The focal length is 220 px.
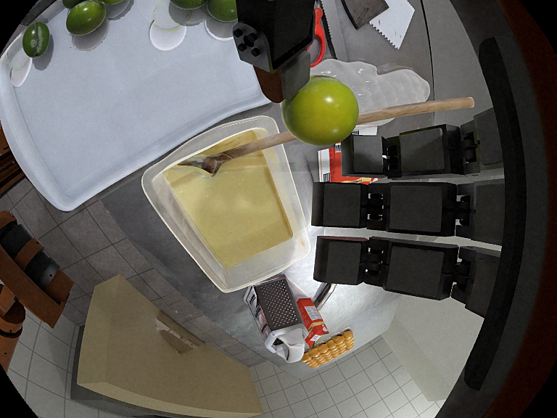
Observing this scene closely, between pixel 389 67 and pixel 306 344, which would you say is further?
pixel 306 344

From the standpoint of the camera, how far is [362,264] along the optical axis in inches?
5.12

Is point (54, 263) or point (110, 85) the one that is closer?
point (54, 263)

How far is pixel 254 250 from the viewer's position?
1.335ft

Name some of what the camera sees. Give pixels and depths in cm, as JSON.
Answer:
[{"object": "box grater", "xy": [286, 339], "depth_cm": 38.2}, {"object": "white toothed scraper", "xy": [389, 27], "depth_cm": 28.7}, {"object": "yellow green lime", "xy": [327, 123], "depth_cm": 11.8}, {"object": "long wooden spoon", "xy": [238, 152], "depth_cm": 26.7}]

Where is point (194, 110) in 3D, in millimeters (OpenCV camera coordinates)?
(-120, -141, 277)

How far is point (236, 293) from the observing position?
506 mm

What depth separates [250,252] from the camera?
406mm

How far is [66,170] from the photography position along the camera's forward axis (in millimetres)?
232

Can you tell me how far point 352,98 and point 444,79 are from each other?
0.56m

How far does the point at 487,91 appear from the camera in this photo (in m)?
0.48

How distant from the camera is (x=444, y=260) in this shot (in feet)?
0.32

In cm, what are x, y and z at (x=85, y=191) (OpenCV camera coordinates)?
(-31.3, -2.8, 25.9)

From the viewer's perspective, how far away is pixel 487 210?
0.235 feet

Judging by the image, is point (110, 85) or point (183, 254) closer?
point (110, 85)

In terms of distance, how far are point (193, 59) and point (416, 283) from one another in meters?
0.34

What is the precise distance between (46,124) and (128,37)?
185 mm

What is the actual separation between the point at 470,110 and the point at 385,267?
78.2cm
